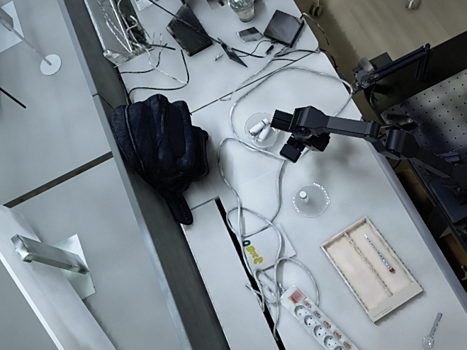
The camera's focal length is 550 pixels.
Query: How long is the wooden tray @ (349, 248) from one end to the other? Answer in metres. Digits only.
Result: 0.29
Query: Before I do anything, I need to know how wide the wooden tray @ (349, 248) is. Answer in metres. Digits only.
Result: 0.18
